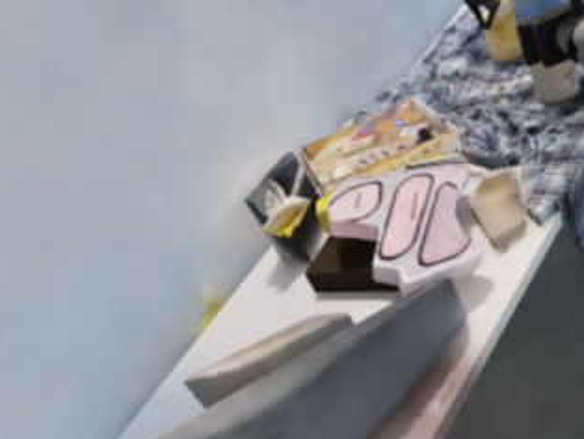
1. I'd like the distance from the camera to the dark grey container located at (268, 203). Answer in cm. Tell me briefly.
I'd say 112.2 cm.
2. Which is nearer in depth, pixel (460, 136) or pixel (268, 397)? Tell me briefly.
pixel (268, 397)
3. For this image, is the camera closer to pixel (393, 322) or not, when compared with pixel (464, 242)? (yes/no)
Yes.
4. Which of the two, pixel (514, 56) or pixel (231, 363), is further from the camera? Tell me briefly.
Pixel (514, 56) is further.
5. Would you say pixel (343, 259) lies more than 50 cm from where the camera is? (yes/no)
Yes.
